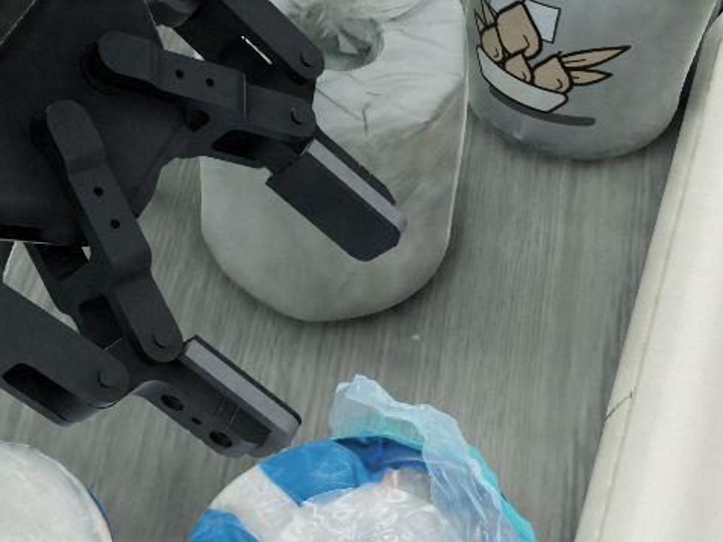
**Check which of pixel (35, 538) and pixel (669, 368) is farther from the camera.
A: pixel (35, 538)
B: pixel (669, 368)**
A

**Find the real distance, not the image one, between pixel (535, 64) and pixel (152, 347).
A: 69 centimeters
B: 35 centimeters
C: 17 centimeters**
B

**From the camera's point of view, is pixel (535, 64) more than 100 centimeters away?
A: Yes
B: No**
B

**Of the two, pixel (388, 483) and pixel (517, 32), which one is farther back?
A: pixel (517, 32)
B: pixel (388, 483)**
A

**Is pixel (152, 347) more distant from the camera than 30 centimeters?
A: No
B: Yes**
B

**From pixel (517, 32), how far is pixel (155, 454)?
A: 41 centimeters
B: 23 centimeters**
B

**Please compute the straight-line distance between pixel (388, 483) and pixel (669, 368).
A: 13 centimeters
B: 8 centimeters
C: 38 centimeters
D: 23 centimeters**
A

